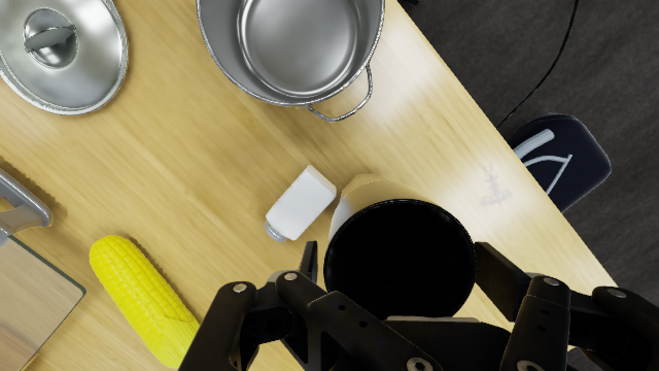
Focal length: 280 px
How distant is the yellow corn located at (131, 278) from the white bottle located at (307, 201) (centimeters)? Leave out the unit.
17.7
Which object, the white bottle located at (307, 201) or the surface at (475, 263), has more distance to the camera?
white bottle located at (307, 201)
Which is the more faraway one, the surface at (632, 241) or the yellow corn located at (131, 278)?
surface at (632, 241)
What is the distance between the surface at (632, 241) and the surface at (247, 350), measured point to point (centimeters)? Leave out the unit.
165.4
Say the depth of the surface at (79, 95). (Unit: centimeters) Leave out the unit.
24.2
Camera-wise, the surface at (247, 350) or the surface at (332, 167), which is closer?
surface at (247, 350)
